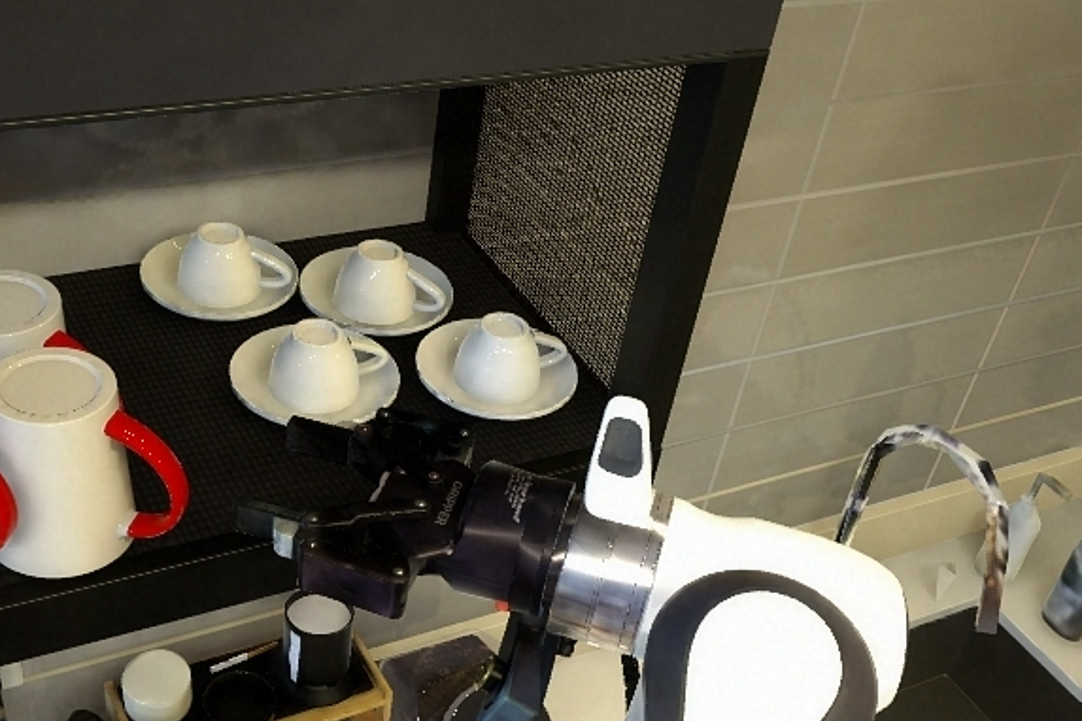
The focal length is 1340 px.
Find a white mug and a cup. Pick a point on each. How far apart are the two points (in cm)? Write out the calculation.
White mug: pixel (76, 518), depth ≈ 76.7 cm
Cup: pixel (312, 348), depth ≈ 90.8 cm
Difference in the image plane ≈ 15.9 cm
Depth difference = 90.8 - 76.7 = 14.1 cm
Straight-line distance = √(difference in the image plane² + depth difference²) = √(15.9² + 14.1²) = 21.3 cm
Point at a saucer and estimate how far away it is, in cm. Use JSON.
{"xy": [429, 370], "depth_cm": 97.6}
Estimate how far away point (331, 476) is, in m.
0.891
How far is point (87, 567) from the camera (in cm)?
79.0
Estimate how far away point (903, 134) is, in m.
1.394
